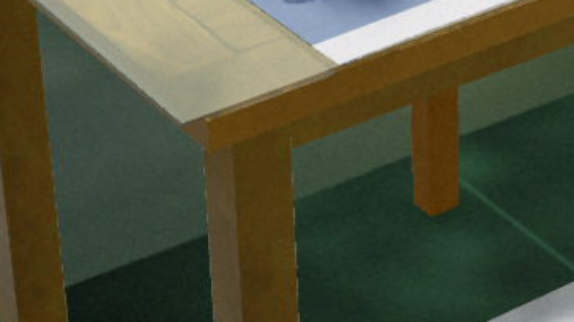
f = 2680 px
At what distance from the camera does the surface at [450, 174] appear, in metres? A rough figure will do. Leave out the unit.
3.9
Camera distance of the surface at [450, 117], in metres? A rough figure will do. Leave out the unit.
3.9
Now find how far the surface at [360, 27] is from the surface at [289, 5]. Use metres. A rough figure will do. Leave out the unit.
0.1
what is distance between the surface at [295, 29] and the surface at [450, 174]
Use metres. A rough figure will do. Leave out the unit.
1.0
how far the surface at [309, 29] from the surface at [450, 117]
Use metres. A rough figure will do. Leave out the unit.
1.0
